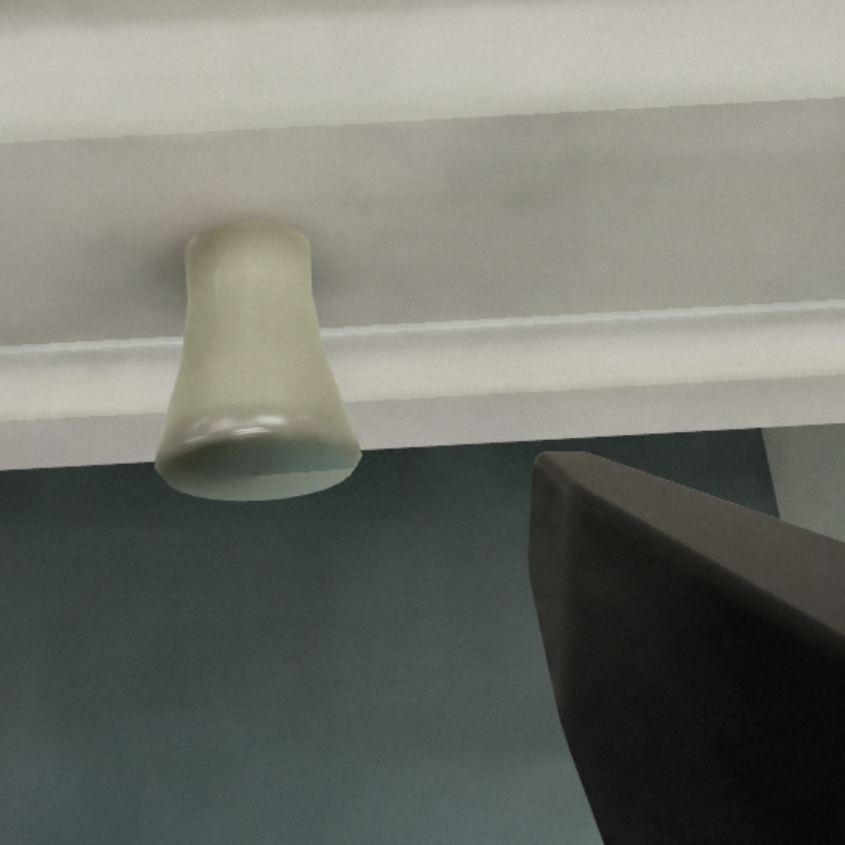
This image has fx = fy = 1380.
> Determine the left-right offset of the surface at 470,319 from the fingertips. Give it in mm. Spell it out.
Right: twenty-five millimetres
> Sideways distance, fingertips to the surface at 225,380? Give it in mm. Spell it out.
Left: two millimetres
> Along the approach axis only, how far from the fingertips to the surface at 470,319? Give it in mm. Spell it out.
Forty-nine millimetres
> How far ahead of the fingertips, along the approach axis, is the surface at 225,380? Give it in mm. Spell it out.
Sixteen millimetres
